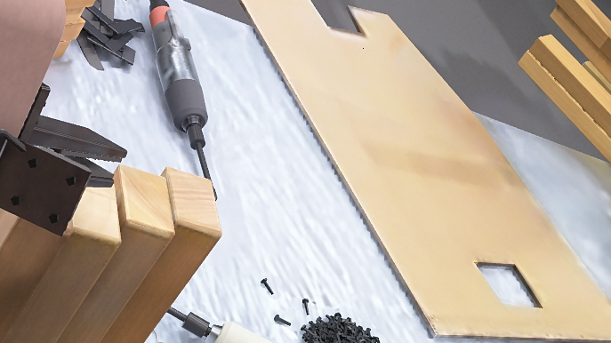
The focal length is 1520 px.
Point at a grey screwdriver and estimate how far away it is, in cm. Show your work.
Position in the image: (184, 75)
Edges: (162, 89), (199, 80)
Size in pixels = sqrt((199 - 162)^2 + (89 - 80)^2) = 38 px
Real size ≈ 4.3 cm
Depth = focal length * real size / size in pixels = 1520 * 4.3 / 38 = 172.0 cm
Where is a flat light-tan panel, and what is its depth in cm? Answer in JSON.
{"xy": [419, 165], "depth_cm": 190.3}
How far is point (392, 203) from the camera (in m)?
1.803
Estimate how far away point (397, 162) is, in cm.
188.2
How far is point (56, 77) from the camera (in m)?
1.654
